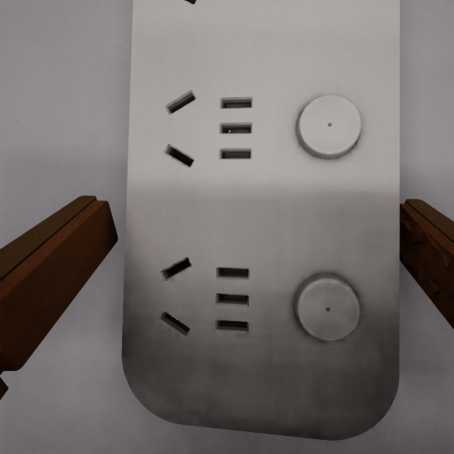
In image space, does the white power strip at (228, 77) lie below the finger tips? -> Nope.
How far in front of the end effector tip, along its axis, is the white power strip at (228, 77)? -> 0.5 inches.
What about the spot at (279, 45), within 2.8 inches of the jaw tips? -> Yep.
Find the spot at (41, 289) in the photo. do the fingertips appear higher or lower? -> Higher.
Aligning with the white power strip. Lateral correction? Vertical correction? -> Left: 0.2 inches, up: 1.3 inches.
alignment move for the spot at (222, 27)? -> Left: 0.3 inches, up: 1.8 inches.
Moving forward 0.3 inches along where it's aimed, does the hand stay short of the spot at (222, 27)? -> Yep.
